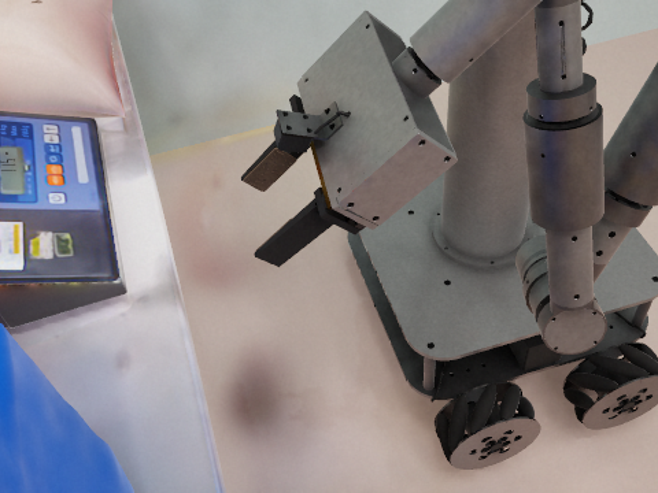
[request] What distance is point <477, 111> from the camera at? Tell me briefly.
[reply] 1.115m from the camera.
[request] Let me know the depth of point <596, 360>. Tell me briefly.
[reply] About 1.344m from the camera.
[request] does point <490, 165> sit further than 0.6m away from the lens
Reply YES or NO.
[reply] YES
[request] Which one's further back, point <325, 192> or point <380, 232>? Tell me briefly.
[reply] Point <380, 232>, by depth.
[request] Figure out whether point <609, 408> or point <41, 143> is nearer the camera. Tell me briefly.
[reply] Looks like point <41, 143>.
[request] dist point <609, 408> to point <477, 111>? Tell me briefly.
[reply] About 0.633m, straight-line.
